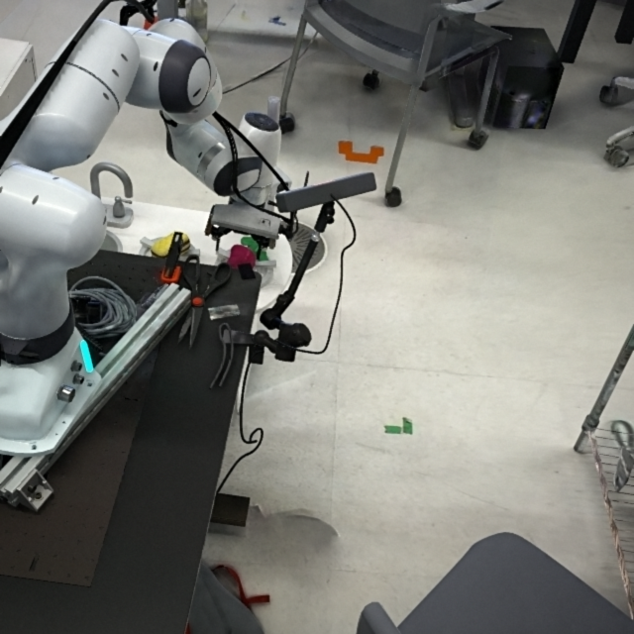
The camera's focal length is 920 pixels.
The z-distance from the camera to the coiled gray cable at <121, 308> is 156 centimetres.
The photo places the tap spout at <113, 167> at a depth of 198 centimetres.
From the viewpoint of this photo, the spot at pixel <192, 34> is 141 centimetres away.
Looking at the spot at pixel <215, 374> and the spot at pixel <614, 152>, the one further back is the spot at pixel <614, 152>.
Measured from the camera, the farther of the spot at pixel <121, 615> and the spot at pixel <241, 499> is the spot at pixel <241, 499>.
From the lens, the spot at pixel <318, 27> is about 282 centimetres away.
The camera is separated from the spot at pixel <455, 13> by 253 centimetres.
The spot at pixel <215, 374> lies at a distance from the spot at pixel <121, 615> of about 43 centimetres.
